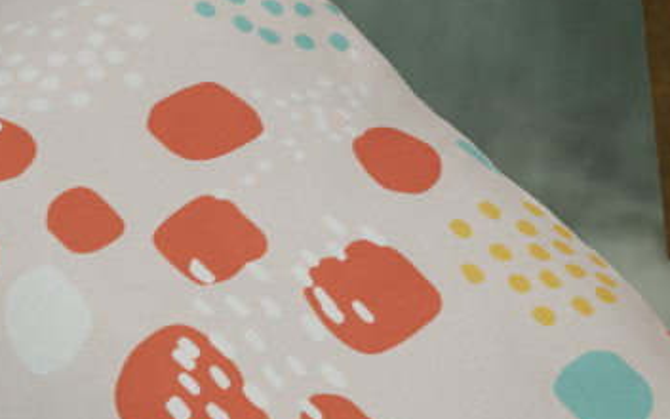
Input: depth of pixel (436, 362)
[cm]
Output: Around 180 cm.
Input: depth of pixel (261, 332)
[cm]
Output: Around 181 cm.
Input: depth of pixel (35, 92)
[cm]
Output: Around 193 cm.
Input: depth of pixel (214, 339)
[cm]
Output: Around 181 cm.
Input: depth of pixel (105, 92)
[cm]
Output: Around 193 cm.
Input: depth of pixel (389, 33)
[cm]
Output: Around 288 cm.
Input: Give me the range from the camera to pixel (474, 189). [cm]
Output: Around 191 cm.
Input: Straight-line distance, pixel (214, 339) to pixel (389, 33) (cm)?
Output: Around 111 cm.
